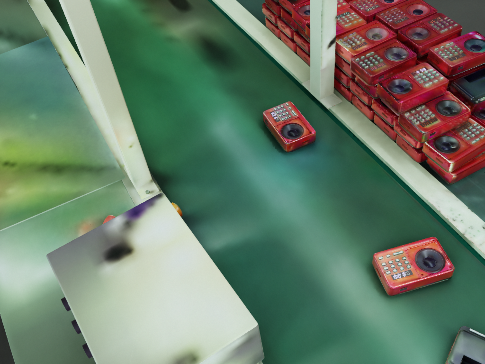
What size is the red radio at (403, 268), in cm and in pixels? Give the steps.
True size: about 11.7 cm
Edges: (378, 276), (447, 255)
Size in the image = sqrt((447 - 378)^2 + (276 - 255)^2) = 72 px
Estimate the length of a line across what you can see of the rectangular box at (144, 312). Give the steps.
True size: about 22.8 cm
Edges: (82, 346), (221, 272)
Size in the image = sqrt((221 - 82)^2 + (346 - 272)^2) = 157 px
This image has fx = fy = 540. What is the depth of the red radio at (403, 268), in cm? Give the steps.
Depth = focal length * true size / size in the image = 540 * 11.7 / 72 = 87.8 cm
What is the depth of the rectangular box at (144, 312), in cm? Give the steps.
Depth = focal length * true size / size in the image = 540 * 22.8 / 157 = 78.4 cm
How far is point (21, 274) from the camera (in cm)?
97.4
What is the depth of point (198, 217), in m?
1.022
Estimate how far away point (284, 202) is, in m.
1.024
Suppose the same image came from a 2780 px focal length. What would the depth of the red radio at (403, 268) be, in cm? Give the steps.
Depth = focal length * true size / size in the image = 2780 * 11.7 / 72 = 451.7 cm
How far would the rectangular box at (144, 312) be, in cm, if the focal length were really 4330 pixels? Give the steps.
Depth = focal length * true size / size in the image = 4330 * 22.8 / 157 = 628.8 cm
